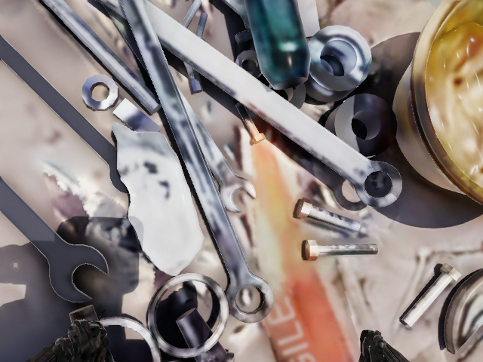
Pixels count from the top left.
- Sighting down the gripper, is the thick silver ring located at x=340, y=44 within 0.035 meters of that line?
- no
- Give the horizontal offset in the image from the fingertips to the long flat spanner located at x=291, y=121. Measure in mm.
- right 25 millimeters
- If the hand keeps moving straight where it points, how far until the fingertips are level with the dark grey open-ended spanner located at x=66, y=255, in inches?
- 5.0 inches
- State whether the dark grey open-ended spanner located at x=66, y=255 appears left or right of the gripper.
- left
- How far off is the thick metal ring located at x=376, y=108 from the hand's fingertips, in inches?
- 7.2 inches
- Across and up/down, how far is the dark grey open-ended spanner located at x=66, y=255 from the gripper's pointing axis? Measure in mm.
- left 96 millimeters and down 63 millimeters
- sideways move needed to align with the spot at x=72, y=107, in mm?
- left 97 millimeters
